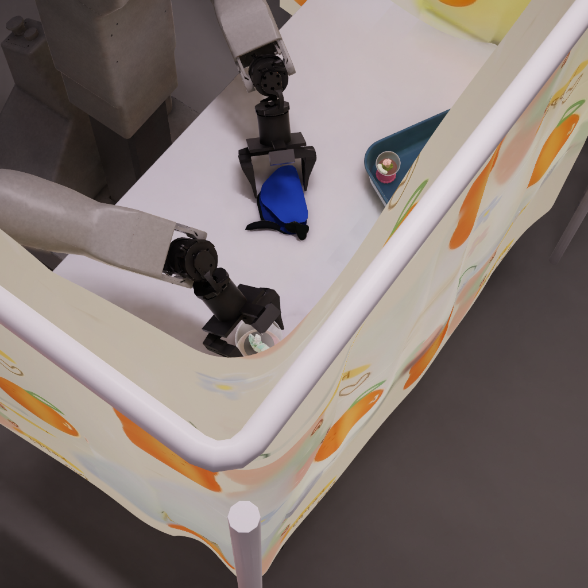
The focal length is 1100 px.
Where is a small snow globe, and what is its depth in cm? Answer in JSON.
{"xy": [383, 173], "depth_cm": 200.0}
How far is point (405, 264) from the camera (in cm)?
90.3
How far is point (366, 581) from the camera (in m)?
2.48
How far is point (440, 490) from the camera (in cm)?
256.5
